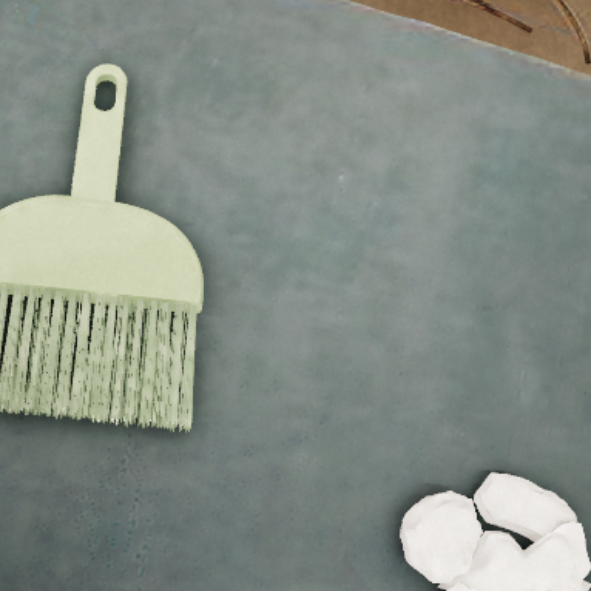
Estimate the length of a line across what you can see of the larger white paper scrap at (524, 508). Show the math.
Real size ≈ 2.6 cm
Endpoints: (515, 532), (535, 484)
Apparent size = √((535 − 515)² + (532 − 484)²) = 52 px
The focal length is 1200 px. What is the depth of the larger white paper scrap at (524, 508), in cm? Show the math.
Distance from the camera = focal length × real size / apparent size = 1200 × 2.6 / 52 = 60.0 cm
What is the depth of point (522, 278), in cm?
64.9
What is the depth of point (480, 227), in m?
0.657
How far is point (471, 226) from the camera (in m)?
0.656
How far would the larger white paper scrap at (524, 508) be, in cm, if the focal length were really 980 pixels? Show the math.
Distance from the camera = focal length × real size / apparent size = 980 × 2.6 / 52 = 49.0 cm
